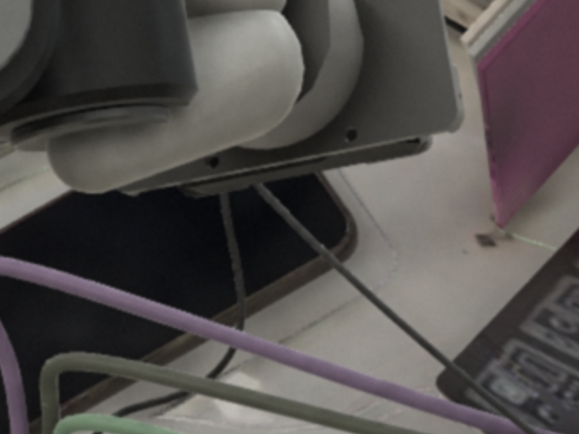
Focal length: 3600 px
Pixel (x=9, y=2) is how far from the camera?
approximately 0.85 metres
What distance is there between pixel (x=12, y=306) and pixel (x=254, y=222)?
approximately 0.09 metres
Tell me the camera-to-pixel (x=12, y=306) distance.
approximately 1.29 metres
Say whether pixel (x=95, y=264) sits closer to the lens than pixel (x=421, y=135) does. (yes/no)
no
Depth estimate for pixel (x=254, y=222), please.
approximately 1.28 metres
